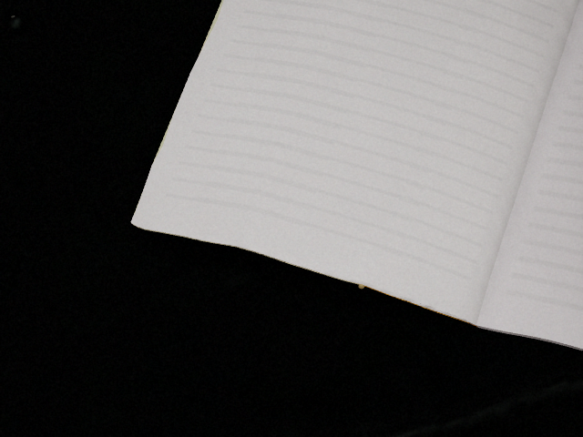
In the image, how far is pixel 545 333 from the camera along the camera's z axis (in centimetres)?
75.3

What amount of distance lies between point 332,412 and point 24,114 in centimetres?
19.2

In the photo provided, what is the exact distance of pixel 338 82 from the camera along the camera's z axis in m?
0.803

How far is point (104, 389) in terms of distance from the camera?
75.6cm

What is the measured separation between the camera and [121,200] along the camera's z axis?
0.800m

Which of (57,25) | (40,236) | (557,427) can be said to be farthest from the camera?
(57,25)

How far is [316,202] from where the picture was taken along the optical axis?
0.775 metres

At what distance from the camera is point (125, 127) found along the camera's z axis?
81.8cm

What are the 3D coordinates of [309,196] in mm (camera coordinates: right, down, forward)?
(7, -9, 776)

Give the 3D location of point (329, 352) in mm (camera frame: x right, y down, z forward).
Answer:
(15, 52, 759)

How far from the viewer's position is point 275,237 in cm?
76.7

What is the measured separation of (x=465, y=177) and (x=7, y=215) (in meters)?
0.188

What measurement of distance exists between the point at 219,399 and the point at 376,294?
0.076 metres

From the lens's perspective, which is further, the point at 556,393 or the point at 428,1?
the point at 428,1

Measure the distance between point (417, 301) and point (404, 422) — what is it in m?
0.049

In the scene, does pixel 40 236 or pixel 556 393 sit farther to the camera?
pixel 40 236

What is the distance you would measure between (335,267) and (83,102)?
5.58 inches

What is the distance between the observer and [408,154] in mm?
788

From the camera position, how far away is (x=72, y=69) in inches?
32.88

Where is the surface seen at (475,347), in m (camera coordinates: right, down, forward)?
(0.072, 0.050, 0.756)

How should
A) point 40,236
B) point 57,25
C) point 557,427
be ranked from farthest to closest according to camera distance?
point 57,25 > point 40,236 > point 557,427

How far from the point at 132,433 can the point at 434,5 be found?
22.6 centimetres

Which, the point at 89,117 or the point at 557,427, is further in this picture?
the point at 89,117
